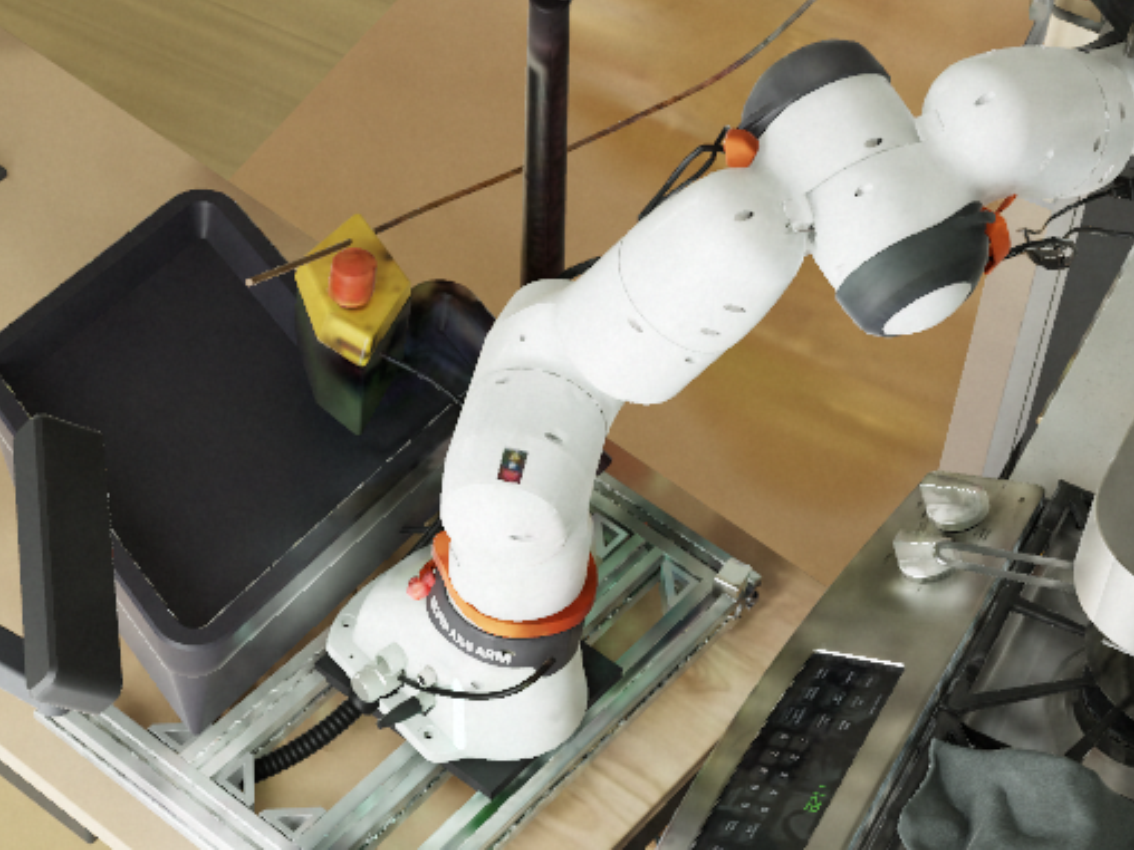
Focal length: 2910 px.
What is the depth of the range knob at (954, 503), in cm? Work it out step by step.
Real size ≈ 5.6 cm
Opposite edges: (924, 503), (988, 503)
Size in the image = 988 - 924 = 64 px
Depth = focal length × real size / size in the image = 2910 × 5.6 / 64 = 254.6 cm
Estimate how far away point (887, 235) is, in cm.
198.6
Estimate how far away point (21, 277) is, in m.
2.73
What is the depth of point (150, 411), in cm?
243.1
